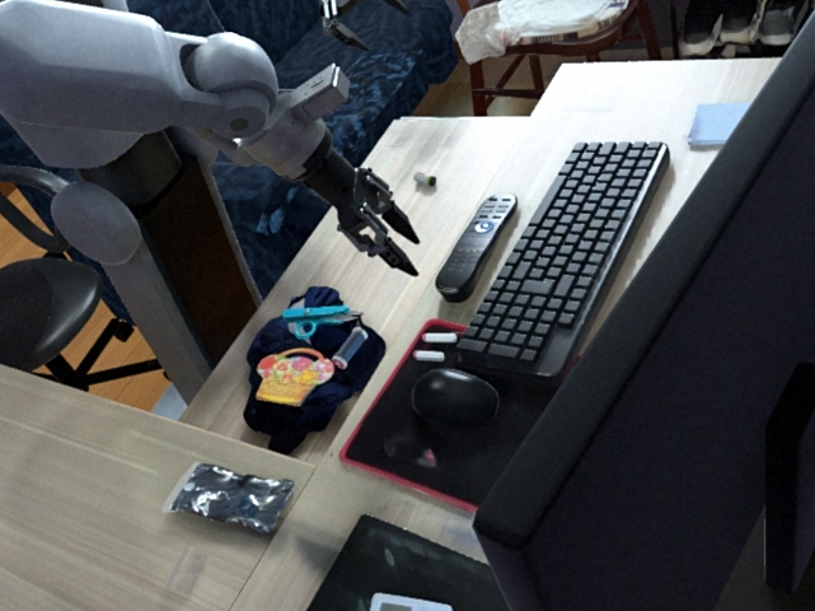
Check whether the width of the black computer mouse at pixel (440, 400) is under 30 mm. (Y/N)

N

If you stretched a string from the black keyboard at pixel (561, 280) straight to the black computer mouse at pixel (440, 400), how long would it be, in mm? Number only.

202

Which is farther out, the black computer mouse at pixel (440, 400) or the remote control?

remote control

